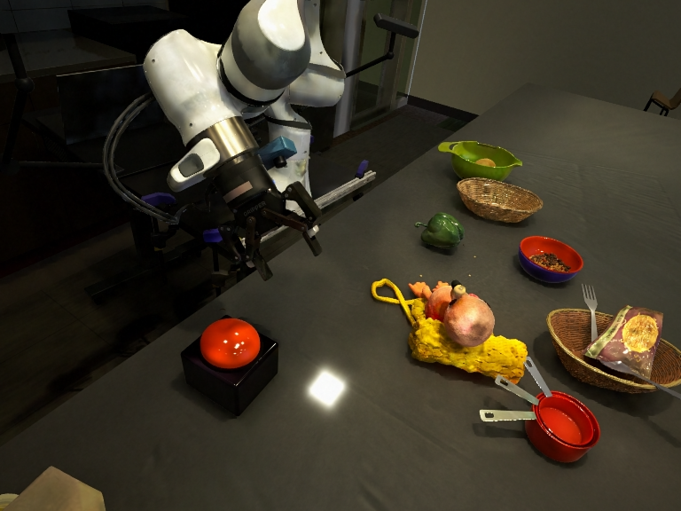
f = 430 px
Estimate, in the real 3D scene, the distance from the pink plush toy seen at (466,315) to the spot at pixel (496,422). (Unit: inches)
6.8

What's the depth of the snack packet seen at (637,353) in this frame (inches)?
28.5

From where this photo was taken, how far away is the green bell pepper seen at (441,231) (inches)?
38.9

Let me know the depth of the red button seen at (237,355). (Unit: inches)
23.5

